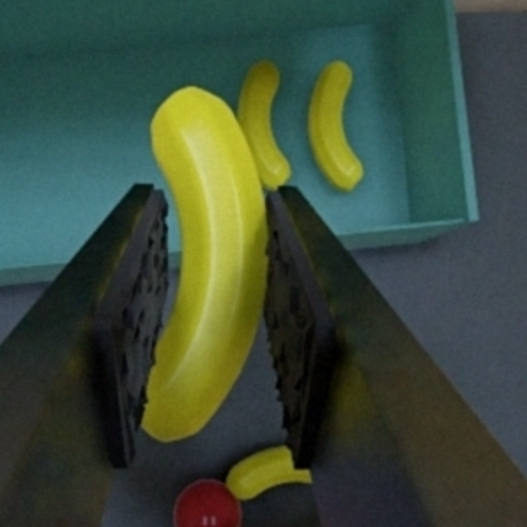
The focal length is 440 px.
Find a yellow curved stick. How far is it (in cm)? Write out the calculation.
Location: (218, 243)
Endpoints: (202, 427), (212, 95)
Size in pixels = sqrt((212 - 202)^2 + (427 - 95)^2) = 332 px
Actual size ≈ 6.2 cm
Distance from the camera = focal length * actual size / size in pixels = 440 * 6.2 / 332 = 8.2 cm
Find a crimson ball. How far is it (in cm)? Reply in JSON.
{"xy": [197, 520], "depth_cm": 20.7}
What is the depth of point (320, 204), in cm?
24.3
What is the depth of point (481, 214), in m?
0.25
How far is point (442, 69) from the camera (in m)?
0.20
